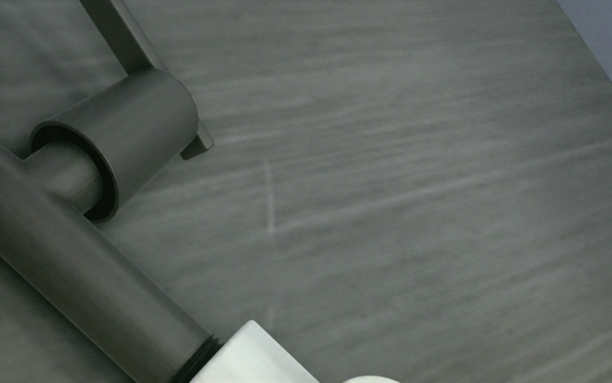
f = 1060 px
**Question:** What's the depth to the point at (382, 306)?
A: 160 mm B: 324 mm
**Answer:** B

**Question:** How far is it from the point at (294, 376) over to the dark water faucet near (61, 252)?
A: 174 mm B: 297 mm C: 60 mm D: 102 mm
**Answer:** C

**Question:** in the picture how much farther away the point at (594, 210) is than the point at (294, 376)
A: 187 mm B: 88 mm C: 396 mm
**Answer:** A

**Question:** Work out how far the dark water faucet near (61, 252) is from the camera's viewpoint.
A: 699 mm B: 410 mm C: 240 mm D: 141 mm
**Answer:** C

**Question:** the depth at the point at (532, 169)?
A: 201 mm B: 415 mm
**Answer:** B

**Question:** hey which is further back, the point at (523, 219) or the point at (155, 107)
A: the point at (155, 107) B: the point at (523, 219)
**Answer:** B

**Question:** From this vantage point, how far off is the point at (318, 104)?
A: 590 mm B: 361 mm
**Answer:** B

